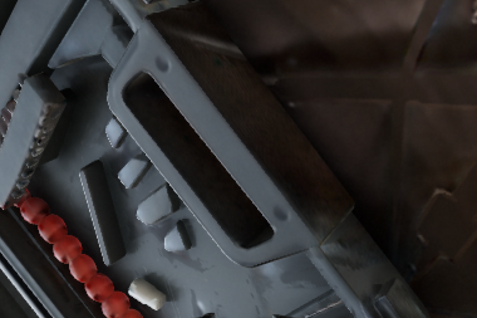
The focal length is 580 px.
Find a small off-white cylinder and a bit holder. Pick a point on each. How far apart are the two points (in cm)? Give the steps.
Small off-white cylinder: pixel (134, 290), depth ≈ 27.9 cm
Bit holder: pixel (9, 164), depth ≈ 26.0 cm
Gap in the image plane ≈ 8.0 cm
Depth gap = 27.9 - 26.0 = 1.9 cm
Straight-line distance = √(gap in the image plane² + depth gap²) = √(8.0² + 1.9²) = 8.2 cm
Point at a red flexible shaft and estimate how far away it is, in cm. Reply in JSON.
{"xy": [29, 211], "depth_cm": 29.0}
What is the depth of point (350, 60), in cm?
18.6
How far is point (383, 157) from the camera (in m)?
0.19
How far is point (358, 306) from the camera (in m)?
0.19
